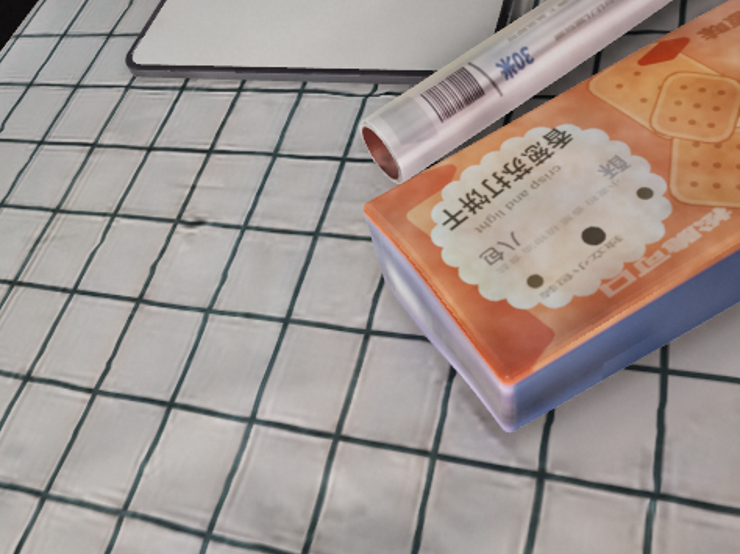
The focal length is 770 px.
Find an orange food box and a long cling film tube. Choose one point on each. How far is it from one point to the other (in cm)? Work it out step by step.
Orange food box: at (700, 147), depth ≈ 27.4 cm
Long cling film tube: at (470, 103), depth ≈ 35.0 cm
Difference in the image plane ≈ 7.6 cm
Depth difference = 35.0 − 27.4 = 7.6 cm
Total distance = √(difference in the image plane² + depth difference²) = √(7.6² + 7.6²) = 10.7 cm
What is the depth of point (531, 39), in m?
0.356
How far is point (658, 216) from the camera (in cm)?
26.2
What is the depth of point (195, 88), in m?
0.447
